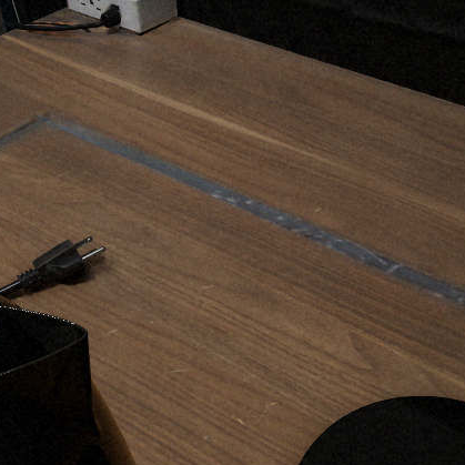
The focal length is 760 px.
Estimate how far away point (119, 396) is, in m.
0.529
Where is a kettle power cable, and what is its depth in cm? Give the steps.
Position in the image: (51, 268)
Edge pixels: (42, 255), (55, 281)
Span in pixels = sqrt((55 - 42)**2 + (281 - 255)**2) = 29 px
Physical span ~ 2.4 cm
Distance = focal length * physical span / span in pixels = 760 * 2.4 / 29 = 62.9 cm
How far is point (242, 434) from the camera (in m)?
0.502
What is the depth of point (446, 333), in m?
0.565
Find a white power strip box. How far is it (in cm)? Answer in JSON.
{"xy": [150, 14], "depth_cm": 96.3}
